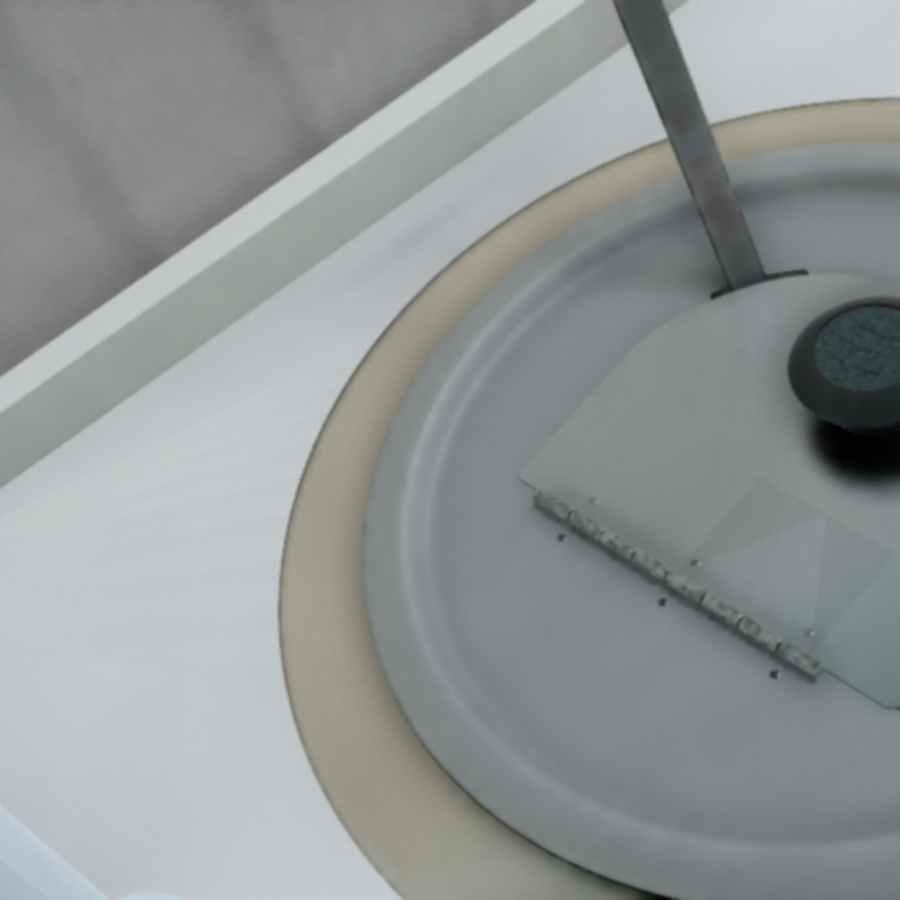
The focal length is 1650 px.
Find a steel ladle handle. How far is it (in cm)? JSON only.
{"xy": [719, 207], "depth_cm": 48.9}
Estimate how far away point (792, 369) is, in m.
0.449
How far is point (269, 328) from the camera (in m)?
0.569
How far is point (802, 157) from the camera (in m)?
0.512
